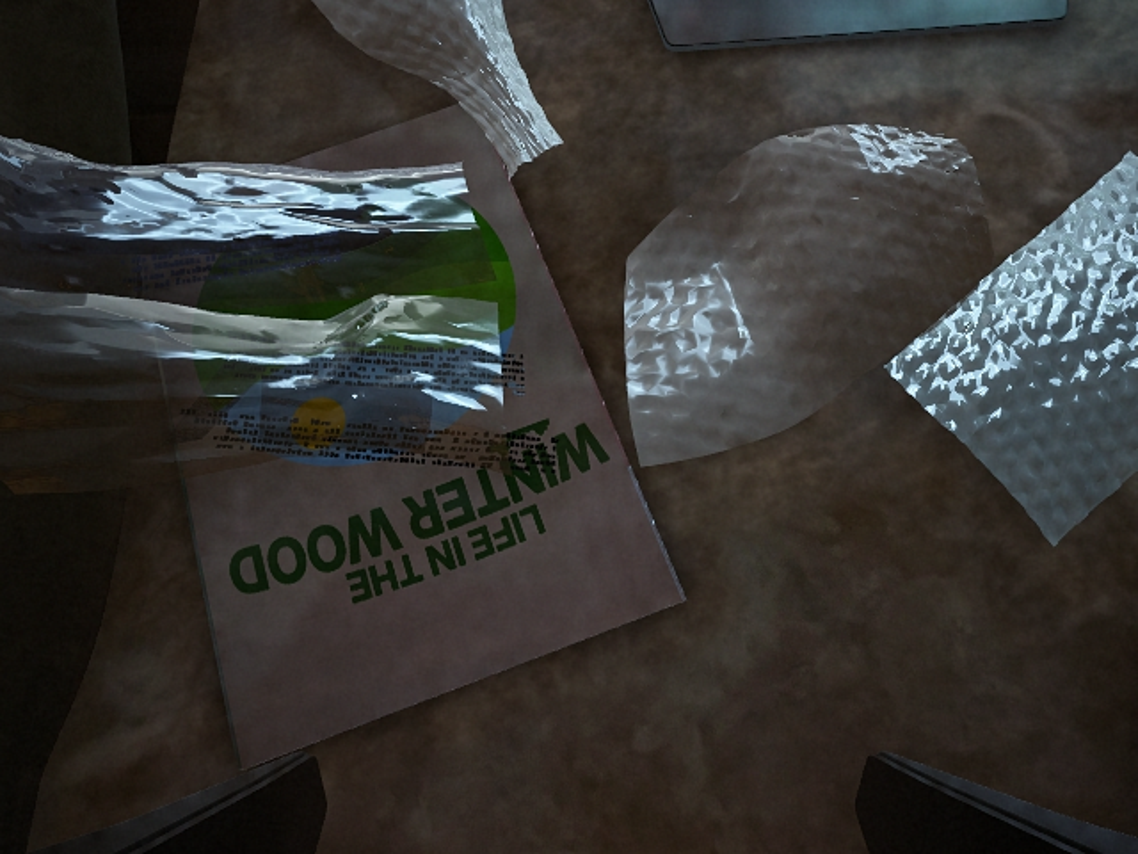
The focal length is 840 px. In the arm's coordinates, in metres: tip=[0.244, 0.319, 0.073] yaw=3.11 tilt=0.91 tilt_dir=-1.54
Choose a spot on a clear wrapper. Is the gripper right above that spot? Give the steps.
Clear wrapper: pixel (82, 424)
Where the gripper would land: (616, 763)
Offset right in the image ~ -0.151 m
Offset up in the image ~ 0.091 m
Image right, in the arm's axes = (cos(yaw), sin(yaw)) = (cos(3.11), sin(3.11)) = (-1.000, 0.032)
Image up, in the arm's axes = (-sin(yaw), cos(yaw)) = (-0.032, -1.000)
Move = offset right * image right + offset up * image up = -0.151 * (-1.000, 0.032) + 0.091 * (-0.032, -1.000) = (0.148, -0.096) m
New position = tip + move = (0.244, 0.319) + (0.148, -0.096) = (0.392, 0.223) m
Length of the move = sqrt(0.148**2 + (-0.096)**2) = 0.176 m
Lined up (within 0.02 m)? 0.176 >= 0.02, so no
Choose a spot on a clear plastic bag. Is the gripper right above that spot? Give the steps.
Clear plastic bag: pixel (344, 228)
Where the gripper would land: (616, 763)
Offset right in the image ~ -0.085 m
Offset up in the image ~ 0.164 m
Image right, in the arm's axes = (cos(yaw), sin(yaw)) = (cos(3.11), sin(3.11)) = (-1.000, 0.032)
Image up, in the arm's axes = (-sin(yaw), cos(yaw)) = (-0.032, -1.000)
Move = offset right * image right + offset up * image up = -0.085 * (-1.000, 0.032) + 0.164 * (-0.032, -1.000) = (0.080, -0.167) m
New position = tip + move = (0.244, 0.319) + (0.080, -0.167) = (0.324, 0.152) m
Length of the move = sqrt(0.080**2 + (-0.167)**2) = 0.185 m
Lined up (within 0.02 m)? 0.185 >= 0.02, so no
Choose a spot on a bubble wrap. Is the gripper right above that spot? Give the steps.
Bubble wrap: pixel (852, 207)
Where the gripper would land: (616, 763)
Offset right in the image ~ 0.081 m
Offset up in the image ~ 0.170 m
Image right, in the arm's axes = (cos(yaw), sin(yaw)) = (cos(3.11), sin(3.11)) = (-1.000, 0.032)
Image up, in the arm's axes = (-sin(yaw), cos(yaw)) = (-0.032, -1.000)
Move = offset right * image right + offset up * image up = 0.081 * (-1.000, 0.032) + 0.170 * (-0.032, -1.000) = (-0.086, -0.167) m
New position = tip + move = (0.244, 0.319) + (-0.086, -0.167) = (0.158, 0.152) m
Length of the move = sqrt((-0.086)**2 + (-0.167)**2) = 0.188 m
Lined up (within 0.02 m)? 0.188 >= 0.02, so no
